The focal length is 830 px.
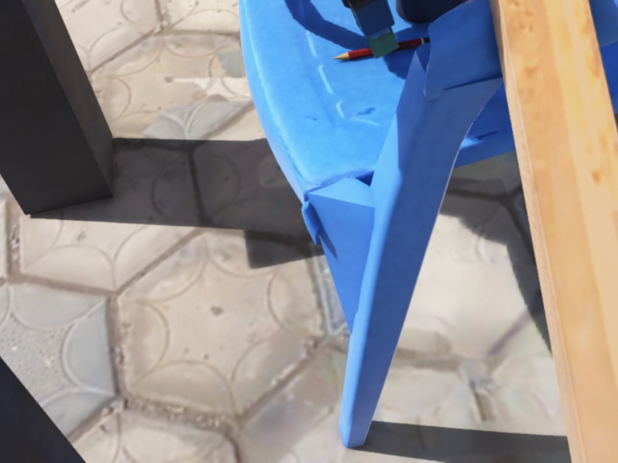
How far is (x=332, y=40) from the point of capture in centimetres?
77.8

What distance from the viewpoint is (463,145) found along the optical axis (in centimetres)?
65.6

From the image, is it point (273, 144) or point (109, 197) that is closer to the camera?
point (273, 144)

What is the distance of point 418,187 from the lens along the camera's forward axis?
58.8cm

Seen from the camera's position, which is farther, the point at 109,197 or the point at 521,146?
the point at 109,197

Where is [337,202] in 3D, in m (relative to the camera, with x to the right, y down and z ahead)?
(0.022, -0.023, 0.654)

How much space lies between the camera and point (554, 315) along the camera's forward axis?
407 millimetres

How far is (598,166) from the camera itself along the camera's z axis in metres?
0.428

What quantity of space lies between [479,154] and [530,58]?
215mm

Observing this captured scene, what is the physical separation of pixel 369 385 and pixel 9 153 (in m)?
0.631

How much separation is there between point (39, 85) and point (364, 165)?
58.1cm

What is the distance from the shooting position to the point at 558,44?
45.4 centimetres

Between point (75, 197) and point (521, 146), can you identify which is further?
point (75, 197)

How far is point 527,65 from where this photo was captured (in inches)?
17.76

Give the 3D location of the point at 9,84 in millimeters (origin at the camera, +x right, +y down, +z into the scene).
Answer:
(-383, -188, 1062)

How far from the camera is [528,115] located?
1.445ft

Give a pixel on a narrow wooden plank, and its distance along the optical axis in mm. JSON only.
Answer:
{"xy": [546, 111], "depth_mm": 441}
